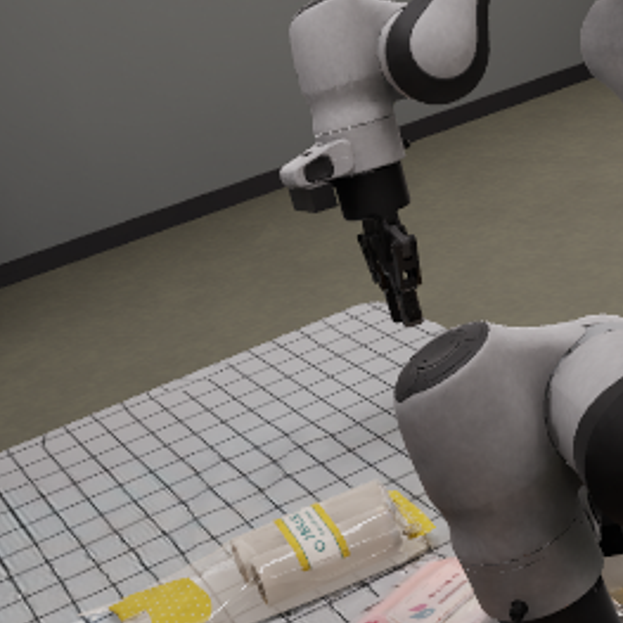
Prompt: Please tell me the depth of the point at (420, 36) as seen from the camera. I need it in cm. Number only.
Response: 117.9

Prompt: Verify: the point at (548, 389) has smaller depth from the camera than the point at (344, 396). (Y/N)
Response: Y

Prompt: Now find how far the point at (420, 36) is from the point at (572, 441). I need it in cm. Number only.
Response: 59.2

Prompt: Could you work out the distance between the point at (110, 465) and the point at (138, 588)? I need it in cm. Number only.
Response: 28.6

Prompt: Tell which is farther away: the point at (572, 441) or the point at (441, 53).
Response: point at (441, 53)

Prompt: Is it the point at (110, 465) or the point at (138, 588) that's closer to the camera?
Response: point at (138, 588)

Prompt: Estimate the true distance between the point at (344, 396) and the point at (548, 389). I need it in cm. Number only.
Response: 79.1

